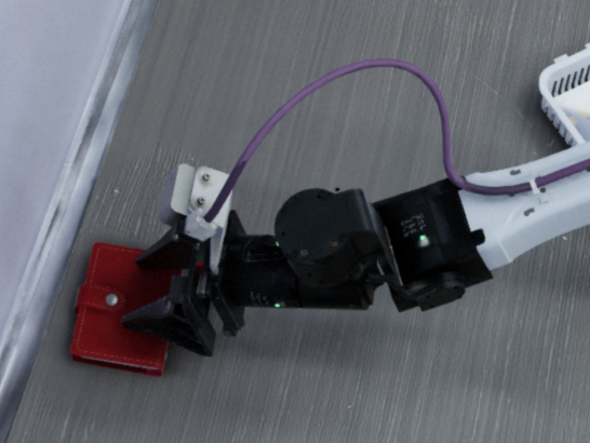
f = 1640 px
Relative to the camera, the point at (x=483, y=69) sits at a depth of 1.5 meters.
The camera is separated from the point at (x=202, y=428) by 1.3 meters.
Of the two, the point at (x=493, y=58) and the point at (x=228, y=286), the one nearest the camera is the point at (x=228, y=286).
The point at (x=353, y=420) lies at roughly 1.3 meters from the camera.
